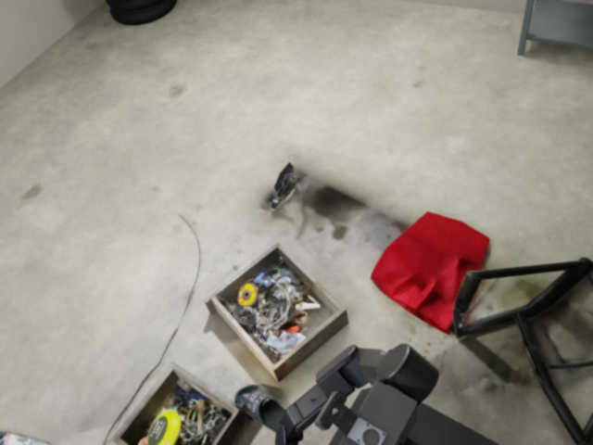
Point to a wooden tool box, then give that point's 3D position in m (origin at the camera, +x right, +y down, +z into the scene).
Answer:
(291, 363), at (-0.020, 0.548, 2.129)

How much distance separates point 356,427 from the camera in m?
1.274

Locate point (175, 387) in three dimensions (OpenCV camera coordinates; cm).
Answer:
(-48.2, 65.9, 218.8)

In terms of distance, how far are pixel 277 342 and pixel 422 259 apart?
2.308 feet

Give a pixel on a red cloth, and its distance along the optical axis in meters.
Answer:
[420, 252], 2.359 meters

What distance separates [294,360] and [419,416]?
0.562m

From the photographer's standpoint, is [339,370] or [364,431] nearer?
[364,431]

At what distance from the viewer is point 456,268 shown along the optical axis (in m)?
2.292

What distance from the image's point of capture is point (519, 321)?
6.851ft

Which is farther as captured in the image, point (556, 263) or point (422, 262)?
point (422, 262)

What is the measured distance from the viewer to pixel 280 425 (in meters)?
1.775

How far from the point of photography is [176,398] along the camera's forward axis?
7.059 feet

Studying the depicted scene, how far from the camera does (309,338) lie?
6.967 ft

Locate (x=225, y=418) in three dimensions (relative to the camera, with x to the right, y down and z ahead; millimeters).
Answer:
(-262, 725, 2031)

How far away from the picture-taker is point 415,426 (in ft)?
5.642

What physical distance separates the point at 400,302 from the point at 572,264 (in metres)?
0.686

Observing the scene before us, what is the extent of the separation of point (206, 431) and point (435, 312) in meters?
0.995

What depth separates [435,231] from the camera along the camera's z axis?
2.433m

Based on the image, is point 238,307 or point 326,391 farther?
point 238,307
